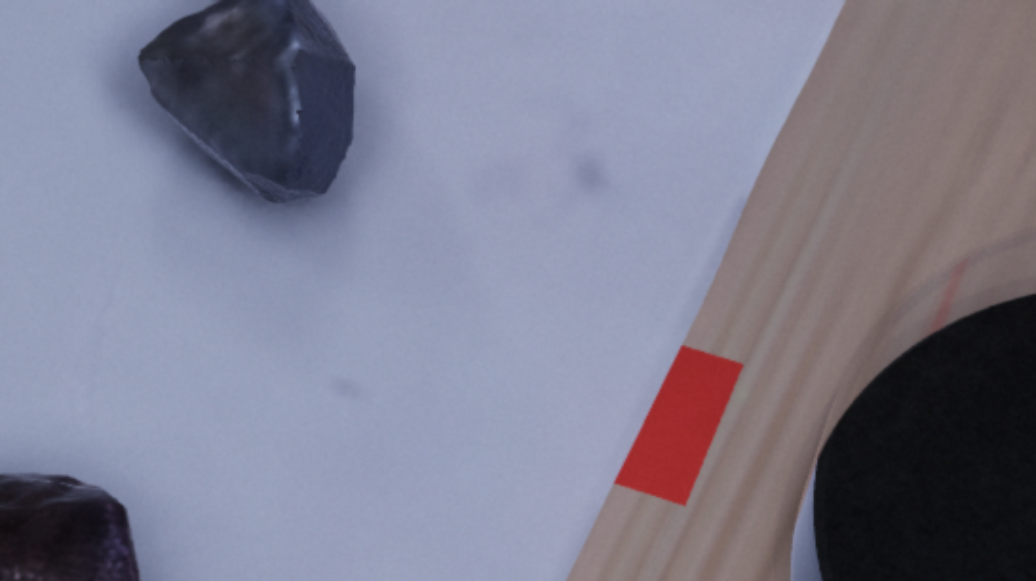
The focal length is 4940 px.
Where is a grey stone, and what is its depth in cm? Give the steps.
Position in the image: (253, 86)
Edge pixels: (195, 13), (343, 161)
Span in the image = √((343 − 195)² + (161 − 13)²) = 209 px
Actual span ≈ 2.3 cm
Distance from the camera = focal length × actual span / span in the image = 4940 × 2.3 / 209 = 54.4 cm
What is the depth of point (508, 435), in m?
0.542
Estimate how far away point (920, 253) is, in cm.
56.2
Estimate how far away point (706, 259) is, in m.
0.558
